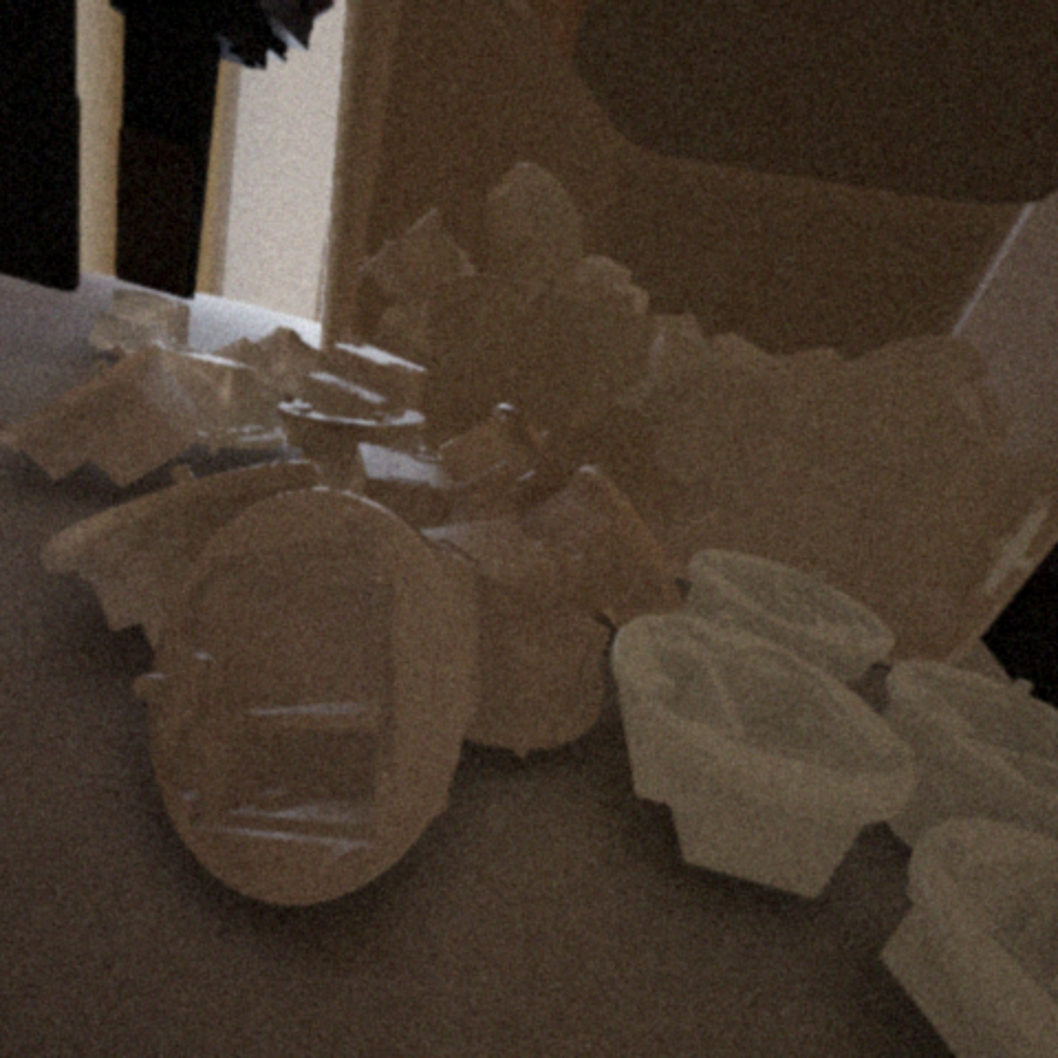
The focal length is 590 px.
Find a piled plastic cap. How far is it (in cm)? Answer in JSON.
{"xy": [724, 759], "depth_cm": 4.9}
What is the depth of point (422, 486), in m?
0.09
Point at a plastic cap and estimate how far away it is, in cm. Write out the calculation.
Pixel: (150, 424)
Edge pixels: (77, 388), (132, 480)
Apparent size = sqrt((132 - 77)^2 + (480 - 388)^2) = 107 px
True size: about 1.7 cm
Distance from the camera = focal length * true size / apparent size = 590 * 1.7 / 107 = 9.4 cm
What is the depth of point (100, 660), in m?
0.06
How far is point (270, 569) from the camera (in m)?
0.05
